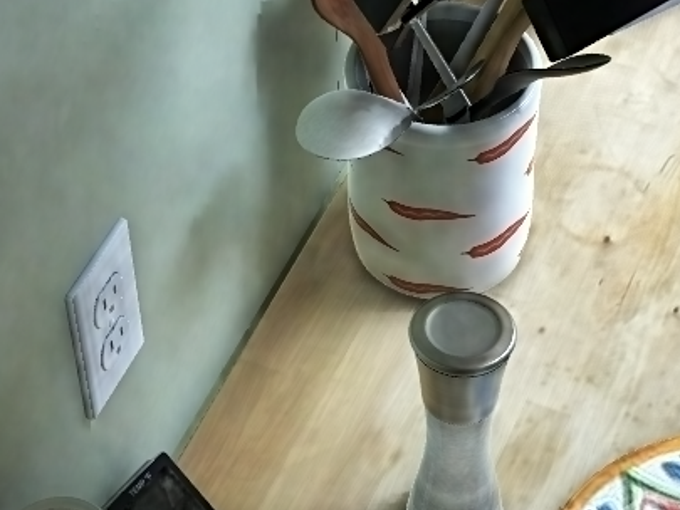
Prompt: I need to know if the metal serving spoon at (366, 126) is closer than 200 centimetres to the camera. True or false?
Response: true

Prompt: Check whether the surface at (623, 403) lies at a greater depth than the surface at (22, 37). True or false?
Response: true

Prompt: Tell me: the grinder at (465, 504) or the surface at (635, 197), which is nearer the camera?
Response: Going with the grinder at (465, 504).

Prompt: Estimate depth: the surface at (353, 450).
Response: The camera is 135 centimetres from the surface at (353, 450).

Prompt: Find the depth of the surface at (271, 94).
Response: Its depth is about 134 centimetres.

Prompt: What distance separates the surface at (172, 244) from the camera?
Response: Looks like 124 centimetres.

